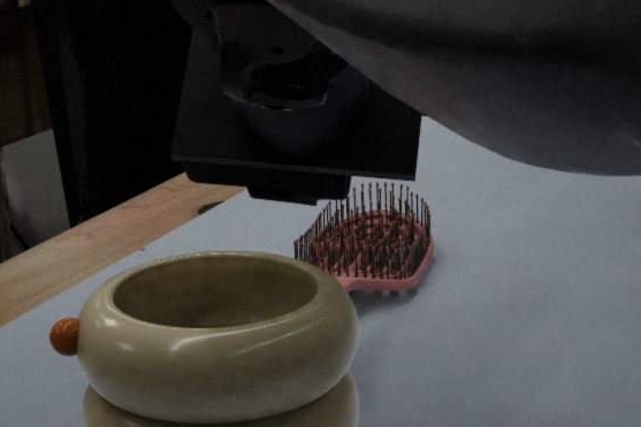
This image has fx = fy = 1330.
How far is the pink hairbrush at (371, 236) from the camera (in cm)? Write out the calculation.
Real span ~ 7.8 cm
Opposite edges: (300, 236), (431, 236)
Span in the image = 431 - 300 = 131 px
Depth = focal length * real span / span in the image = 1330 * 7.8 / 131 = 79.2 cm
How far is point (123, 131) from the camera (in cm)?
207.5
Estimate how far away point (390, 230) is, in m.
0.77
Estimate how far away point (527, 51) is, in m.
0.32
